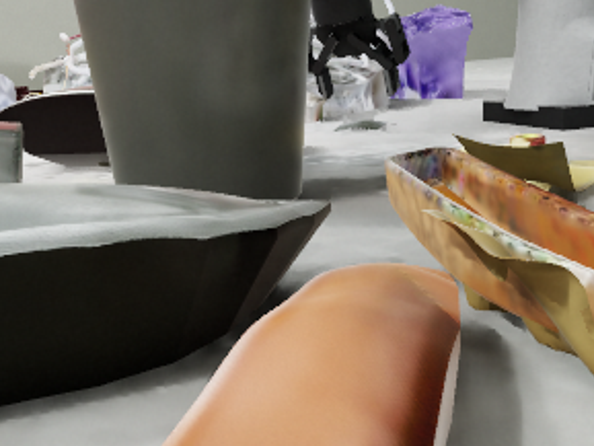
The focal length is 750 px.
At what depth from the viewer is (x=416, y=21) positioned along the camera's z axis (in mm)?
1413

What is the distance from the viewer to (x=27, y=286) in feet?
0.801

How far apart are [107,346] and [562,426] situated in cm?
15.5

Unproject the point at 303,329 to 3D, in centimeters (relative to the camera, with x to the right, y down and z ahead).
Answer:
(0.2, 3.0, 20.8)

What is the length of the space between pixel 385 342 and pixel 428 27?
1.248m

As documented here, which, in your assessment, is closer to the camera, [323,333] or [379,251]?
[323,333]

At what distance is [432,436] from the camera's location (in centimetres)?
17.3

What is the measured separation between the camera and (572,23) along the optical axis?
903 mm

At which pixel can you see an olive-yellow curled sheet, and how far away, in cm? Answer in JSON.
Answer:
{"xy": [553, 280], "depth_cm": 25.7}

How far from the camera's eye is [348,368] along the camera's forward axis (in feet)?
0.623

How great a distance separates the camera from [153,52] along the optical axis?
0.512 m

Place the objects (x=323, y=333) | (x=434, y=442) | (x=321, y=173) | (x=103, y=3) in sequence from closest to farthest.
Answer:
1. (x=434, y=442)
2. (x=323, y=333)
3. (x=103, y=3)
4. (x=321, y=173)

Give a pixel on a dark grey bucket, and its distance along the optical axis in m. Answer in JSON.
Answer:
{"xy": [218, 77], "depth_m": 0.519}

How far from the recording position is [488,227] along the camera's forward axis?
305mm

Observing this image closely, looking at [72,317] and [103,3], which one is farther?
[103,3]

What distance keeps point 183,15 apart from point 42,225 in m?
0.285

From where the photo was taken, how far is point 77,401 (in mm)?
264

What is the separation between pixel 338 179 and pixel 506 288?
38.9 centimetres

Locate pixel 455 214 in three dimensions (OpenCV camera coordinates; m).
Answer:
(0.067, -0.003, 0.327)
